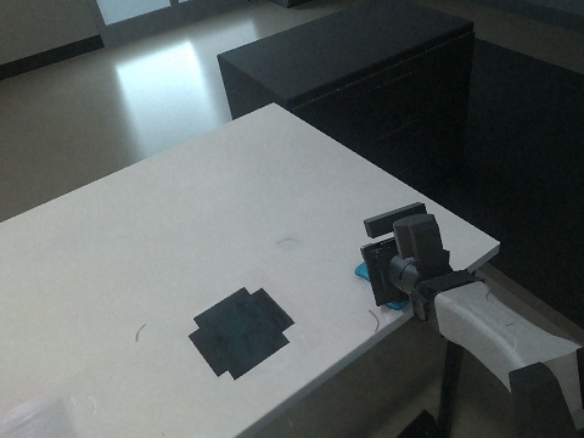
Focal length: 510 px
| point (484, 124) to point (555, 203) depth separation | 50 cm. |
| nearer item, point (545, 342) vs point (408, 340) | Point (545, 342). |
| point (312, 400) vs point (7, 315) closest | Point (7, 315). |
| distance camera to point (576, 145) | 230 cm. |
